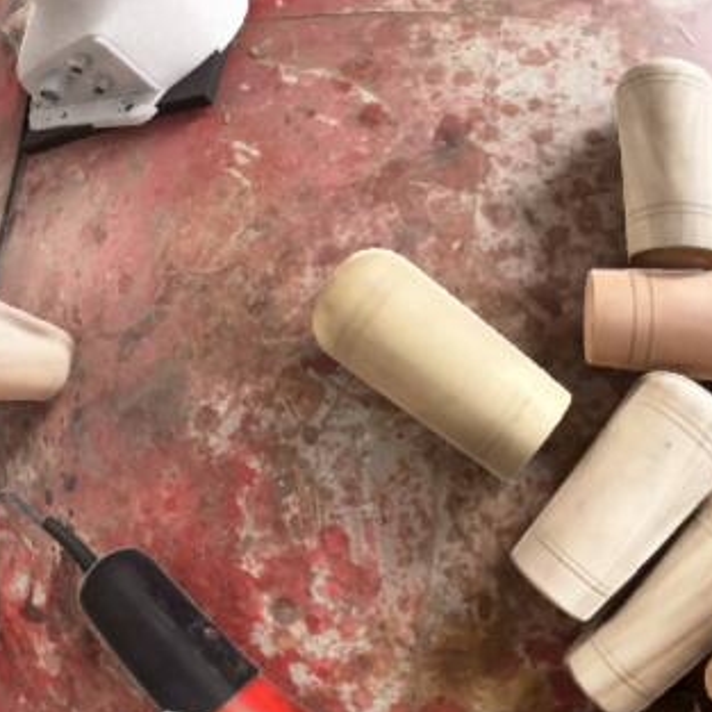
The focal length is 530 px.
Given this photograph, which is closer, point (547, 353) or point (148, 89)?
point (547, 353)

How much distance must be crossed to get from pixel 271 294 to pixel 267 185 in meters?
0.078

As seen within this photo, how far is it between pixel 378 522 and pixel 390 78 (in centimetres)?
29.5

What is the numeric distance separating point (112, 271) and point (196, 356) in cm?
10.6

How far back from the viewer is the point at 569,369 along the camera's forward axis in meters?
0.285

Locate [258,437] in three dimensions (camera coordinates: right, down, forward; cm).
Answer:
(-6.1, 4.8, 32.4)

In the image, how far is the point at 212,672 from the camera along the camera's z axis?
0.257 metres

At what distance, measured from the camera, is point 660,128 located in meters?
0.238

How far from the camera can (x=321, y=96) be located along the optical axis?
35.5 cm

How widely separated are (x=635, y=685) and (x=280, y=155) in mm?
385

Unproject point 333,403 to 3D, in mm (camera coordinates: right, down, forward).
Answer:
(-13, 28, 315)

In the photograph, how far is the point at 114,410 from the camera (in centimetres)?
35.4

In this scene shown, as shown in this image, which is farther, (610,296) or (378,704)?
(378,704)

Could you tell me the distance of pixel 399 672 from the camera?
0.281m

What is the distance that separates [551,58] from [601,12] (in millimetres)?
68

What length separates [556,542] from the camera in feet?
0.742

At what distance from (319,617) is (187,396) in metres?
0.162

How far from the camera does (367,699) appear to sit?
28.2 cm

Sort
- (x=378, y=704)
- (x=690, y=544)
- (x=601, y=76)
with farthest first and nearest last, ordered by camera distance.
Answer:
(x=601, y=76) > (x=378, y=704) > (x=690, y=544)

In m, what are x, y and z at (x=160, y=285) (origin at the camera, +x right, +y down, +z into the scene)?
(-0.138, -0.051, 0.359)

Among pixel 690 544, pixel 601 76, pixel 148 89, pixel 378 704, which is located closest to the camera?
pixel 690 544

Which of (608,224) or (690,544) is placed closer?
(690,544)

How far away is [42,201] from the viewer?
1.346 ft
